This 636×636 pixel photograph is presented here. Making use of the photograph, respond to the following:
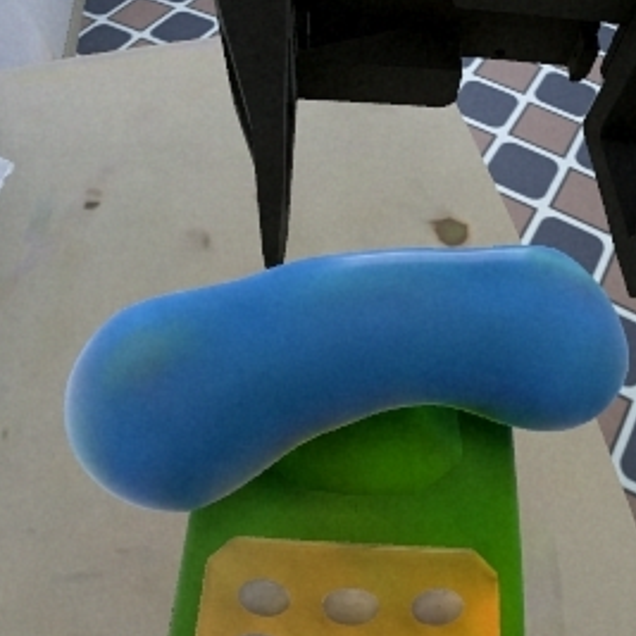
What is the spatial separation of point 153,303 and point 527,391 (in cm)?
5.1

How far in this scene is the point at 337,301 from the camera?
0.08 m

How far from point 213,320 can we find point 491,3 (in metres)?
0.13

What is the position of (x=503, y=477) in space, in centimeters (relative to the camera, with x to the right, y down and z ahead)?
(2.7, 2.4, 9.9)

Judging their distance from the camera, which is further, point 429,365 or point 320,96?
point 320,96

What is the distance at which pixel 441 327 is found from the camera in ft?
0.28

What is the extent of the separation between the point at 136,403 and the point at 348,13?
16.7cm

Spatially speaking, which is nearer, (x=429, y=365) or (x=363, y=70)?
(x=429, y=365)

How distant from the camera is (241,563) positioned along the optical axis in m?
0.09

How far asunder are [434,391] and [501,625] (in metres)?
0.03

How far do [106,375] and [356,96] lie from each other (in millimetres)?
156

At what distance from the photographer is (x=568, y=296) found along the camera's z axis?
91 millimetres

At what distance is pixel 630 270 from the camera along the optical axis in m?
0.17

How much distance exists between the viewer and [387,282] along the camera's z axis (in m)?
0.09

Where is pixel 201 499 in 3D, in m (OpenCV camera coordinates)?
(-0.015, 0.024, 0.088)

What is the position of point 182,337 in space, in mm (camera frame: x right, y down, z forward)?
(-17, 3, 86)

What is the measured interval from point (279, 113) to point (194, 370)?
0.09m

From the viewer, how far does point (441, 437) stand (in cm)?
9.9

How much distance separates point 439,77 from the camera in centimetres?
20.4

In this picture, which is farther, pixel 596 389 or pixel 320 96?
pixel 320 96

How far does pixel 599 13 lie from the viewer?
0.553ft
